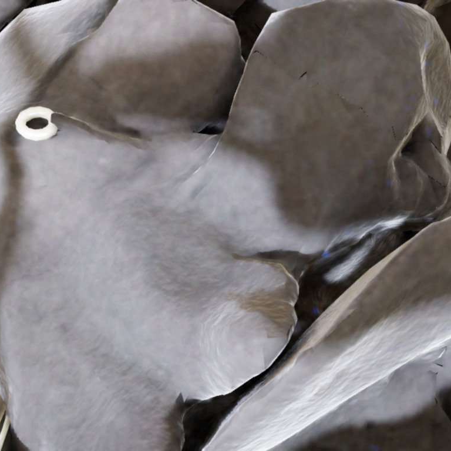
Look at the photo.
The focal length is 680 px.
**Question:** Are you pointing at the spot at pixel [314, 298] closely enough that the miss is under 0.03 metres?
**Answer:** yes

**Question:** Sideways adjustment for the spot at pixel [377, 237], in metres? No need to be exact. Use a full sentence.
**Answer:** In the left-right direction, the spot at pixel [377, 237] is displaced from the claw by 0.02 metres right.

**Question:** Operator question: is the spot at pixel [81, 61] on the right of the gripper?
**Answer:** no

